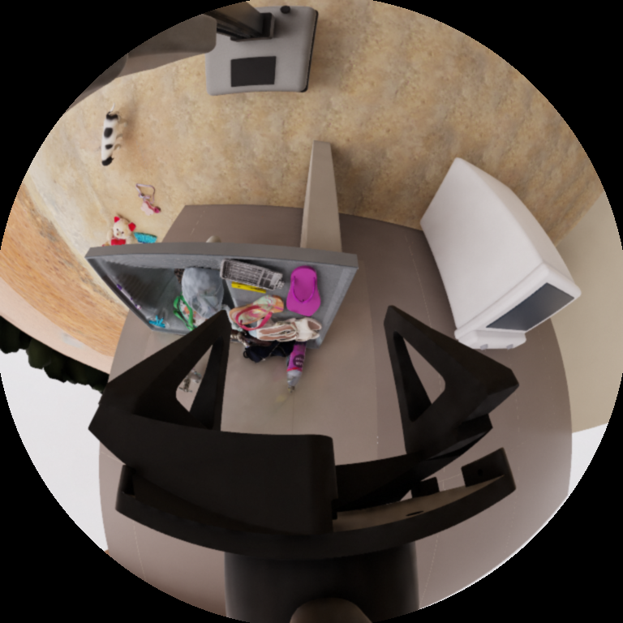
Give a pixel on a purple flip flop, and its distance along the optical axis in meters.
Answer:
[306, 288], 0.580 meters

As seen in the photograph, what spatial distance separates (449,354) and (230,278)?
545 millimetres

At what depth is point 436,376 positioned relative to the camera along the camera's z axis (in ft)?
3.223

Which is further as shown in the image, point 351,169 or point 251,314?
point 351,169

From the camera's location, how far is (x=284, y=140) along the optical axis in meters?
1.001

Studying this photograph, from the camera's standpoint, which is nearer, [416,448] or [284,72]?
[416,448]

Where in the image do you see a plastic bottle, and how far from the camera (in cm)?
[296,365], 86.2 cm

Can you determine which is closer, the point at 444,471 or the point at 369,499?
the point at 369,499

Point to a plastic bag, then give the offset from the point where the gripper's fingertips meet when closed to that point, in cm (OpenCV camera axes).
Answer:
(204, 285), offset (-33.8, -8.6, 51.3)

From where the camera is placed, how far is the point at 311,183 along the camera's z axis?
72.0 centimetres

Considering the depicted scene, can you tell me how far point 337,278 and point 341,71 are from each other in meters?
1.121

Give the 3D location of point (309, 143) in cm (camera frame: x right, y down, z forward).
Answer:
(-1.2, -98.3, 102.2)

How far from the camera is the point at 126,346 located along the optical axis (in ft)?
2.750

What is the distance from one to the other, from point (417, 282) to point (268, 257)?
1.108 metres

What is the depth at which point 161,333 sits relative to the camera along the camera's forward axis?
0.906 meters

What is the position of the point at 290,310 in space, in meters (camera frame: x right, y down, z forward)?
(-0.068, -0.004, 0.691)

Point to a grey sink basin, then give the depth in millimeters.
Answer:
(146,281), 690 millimeters

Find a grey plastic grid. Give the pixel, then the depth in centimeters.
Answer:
[254, 273], 52.5 centimeters

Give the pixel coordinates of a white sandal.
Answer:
(269, 328)

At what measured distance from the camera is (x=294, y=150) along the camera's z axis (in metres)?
1.061

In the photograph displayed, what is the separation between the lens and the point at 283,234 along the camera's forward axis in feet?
4.285

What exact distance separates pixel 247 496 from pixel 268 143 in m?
1.445

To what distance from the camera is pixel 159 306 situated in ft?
2.697
